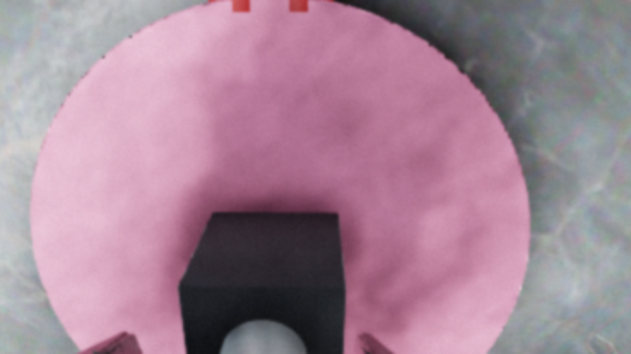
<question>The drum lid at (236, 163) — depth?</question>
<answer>The drum lid at (236, 163) is at a depth of 0.10 metres.</answer>
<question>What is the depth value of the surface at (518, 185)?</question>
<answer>The depth at the surface at (518, 185) is 0.10 metres.</answer>
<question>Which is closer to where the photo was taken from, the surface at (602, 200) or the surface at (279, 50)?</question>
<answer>Between the surface at (602, 200) and the surface at (279, 50), the one more in the foreground is the surface at (279, 50).</answer>
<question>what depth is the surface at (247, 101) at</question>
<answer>The z-distance from the camera to the surface at (247, 101) is 0.10 metres.</answer>
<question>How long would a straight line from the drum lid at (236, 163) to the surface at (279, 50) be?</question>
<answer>The 3D distance between the drum lid at (236, 163) and the surface at (279, 50) comes to 0.02 metres.</answer>
